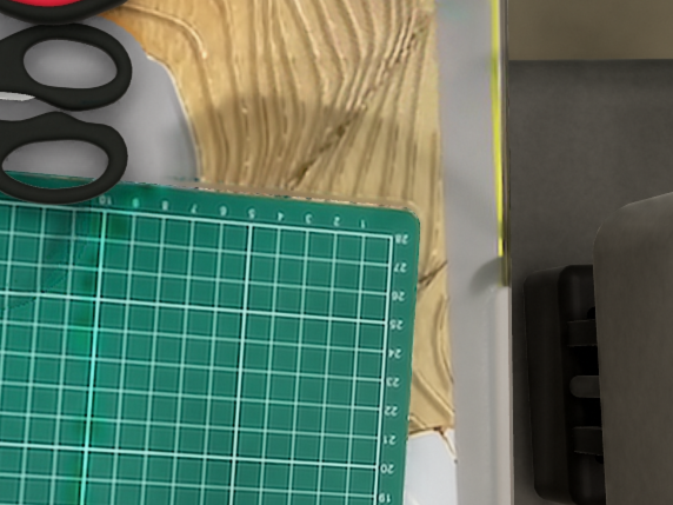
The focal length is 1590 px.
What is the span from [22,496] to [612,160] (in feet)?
2.31

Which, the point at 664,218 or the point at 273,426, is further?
the point at 664,218

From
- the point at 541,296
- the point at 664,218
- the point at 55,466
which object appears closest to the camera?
the point at 55,466

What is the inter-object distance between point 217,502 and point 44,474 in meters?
0.06

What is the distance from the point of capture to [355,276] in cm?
55.1

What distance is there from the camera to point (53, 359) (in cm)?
52.7

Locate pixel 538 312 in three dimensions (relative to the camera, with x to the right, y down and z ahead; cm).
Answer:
(13.7, 4.1, 108.4)

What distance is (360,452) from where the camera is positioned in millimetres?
547

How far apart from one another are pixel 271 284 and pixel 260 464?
6.1 centimetres

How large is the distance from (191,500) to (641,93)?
701 mm

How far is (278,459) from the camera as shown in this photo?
0.54 metres

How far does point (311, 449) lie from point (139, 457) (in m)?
0.06

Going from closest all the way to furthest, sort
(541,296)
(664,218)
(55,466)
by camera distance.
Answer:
(55,466)
(664,218)
(541,296)

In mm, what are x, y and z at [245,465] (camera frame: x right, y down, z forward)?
(-31, 72, 538)

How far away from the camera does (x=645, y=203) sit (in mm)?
642

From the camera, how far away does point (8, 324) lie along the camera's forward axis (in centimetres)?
52.5

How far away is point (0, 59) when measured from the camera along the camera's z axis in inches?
20.71

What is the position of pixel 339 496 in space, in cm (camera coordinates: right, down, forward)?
(0.1, 8.3, 54.4)

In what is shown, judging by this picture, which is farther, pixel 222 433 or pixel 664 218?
pixel 664 218

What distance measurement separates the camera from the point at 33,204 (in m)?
0.53

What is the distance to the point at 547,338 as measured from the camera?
3.502 feet

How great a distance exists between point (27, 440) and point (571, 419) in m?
0.57

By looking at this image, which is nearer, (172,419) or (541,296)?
(172,419)
